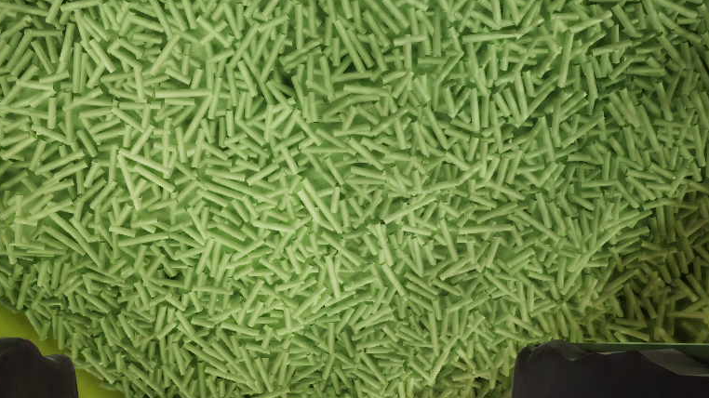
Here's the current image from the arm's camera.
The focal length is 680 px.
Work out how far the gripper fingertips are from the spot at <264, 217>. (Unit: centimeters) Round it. 9
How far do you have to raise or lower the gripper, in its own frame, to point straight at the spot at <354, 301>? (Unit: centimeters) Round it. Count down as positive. 6
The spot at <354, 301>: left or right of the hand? right
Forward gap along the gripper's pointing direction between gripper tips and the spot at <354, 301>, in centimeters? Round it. 8
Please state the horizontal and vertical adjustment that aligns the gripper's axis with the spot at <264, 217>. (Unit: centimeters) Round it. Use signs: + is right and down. [-1, 4]
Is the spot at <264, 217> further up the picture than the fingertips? yes
